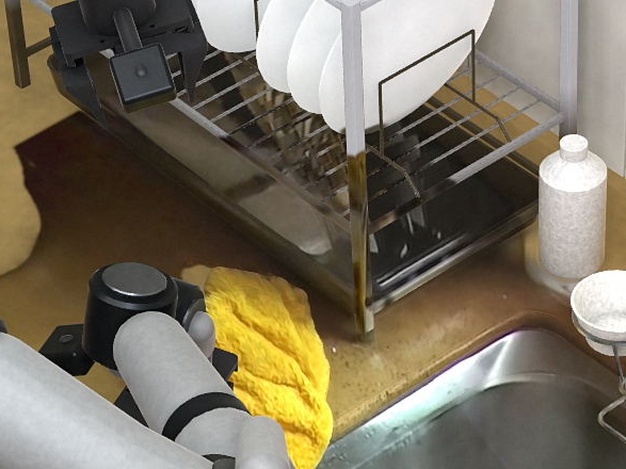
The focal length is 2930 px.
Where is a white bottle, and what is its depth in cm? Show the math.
Location: (568, 203)
Edges: (538, 214), (605, 214)
Span in pixels = 605 - 538 = 67 px
True span ≈ 5.7 cm
Distance = focal length * true span / span in pixels = 2930 * 5.7 / 67 = 249.3 cm
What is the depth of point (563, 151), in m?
2.485
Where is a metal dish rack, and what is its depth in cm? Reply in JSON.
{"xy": [360, 229], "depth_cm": 242.1}
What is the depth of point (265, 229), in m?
2.581
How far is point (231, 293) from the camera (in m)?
2.486
